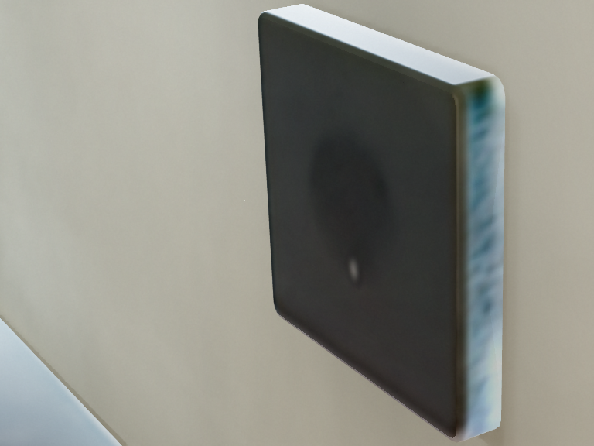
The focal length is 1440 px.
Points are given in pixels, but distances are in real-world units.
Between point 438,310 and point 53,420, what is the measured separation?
29.8cm

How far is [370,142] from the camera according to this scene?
0.331 m

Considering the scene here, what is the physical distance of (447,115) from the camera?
301 mm

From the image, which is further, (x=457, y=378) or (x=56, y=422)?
(x=56, y=422)

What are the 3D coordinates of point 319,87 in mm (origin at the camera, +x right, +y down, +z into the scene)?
(5, -32, 344)

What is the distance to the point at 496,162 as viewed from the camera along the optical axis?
0.307 m

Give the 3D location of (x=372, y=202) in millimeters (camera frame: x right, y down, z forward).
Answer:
(18, -5, 336)

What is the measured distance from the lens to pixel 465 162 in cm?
30.2

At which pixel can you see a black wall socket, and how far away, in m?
[429,330], 0.328 m

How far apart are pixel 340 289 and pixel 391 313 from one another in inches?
0.89

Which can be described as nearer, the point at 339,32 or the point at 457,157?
the point at 457,157

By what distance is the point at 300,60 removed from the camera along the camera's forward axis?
349mm

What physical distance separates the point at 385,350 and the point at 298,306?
4.1cm

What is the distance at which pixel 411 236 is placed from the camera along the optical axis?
325 millimetres

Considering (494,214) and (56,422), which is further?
(56,422)

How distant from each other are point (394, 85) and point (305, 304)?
83 mm

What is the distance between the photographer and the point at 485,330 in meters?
0.321

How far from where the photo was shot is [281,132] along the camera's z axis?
367 millimetres
